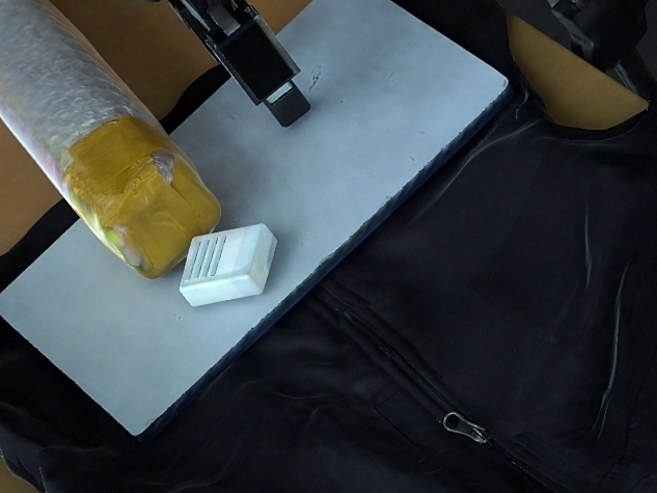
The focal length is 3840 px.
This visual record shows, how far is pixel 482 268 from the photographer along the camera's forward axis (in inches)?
84.15

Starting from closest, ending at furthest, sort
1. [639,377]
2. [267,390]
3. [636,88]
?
[639,377] → [267,390] → [636,88]

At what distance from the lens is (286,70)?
2243 millimetres

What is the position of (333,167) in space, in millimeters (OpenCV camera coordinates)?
(3, -46, 2250)

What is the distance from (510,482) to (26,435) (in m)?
0.334

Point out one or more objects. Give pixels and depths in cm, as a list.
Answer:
- small white block (215, 264): 221.7 cm

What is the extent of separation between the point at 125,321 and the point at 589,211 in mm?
324

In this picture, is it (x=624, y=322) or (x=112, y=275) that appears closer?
(x=624, y=322)

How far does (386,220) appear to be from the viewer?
2213 millimetres

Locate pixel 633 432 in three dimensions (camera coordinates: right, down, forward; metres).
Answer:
(0.157, 0.096, 1.979)

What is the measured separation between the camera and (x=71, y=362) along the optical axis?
225.9 centimetres

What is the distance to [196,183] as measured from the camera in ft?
7.378

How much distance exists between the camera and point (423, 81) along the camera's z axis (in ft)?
7.414

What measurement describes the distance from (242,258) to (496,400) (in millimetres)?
219

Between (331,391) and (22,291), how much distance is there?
0.281 m

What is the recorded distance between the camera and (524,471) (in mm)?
2008

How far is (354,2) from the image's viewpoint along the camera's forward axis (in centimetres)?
234.7
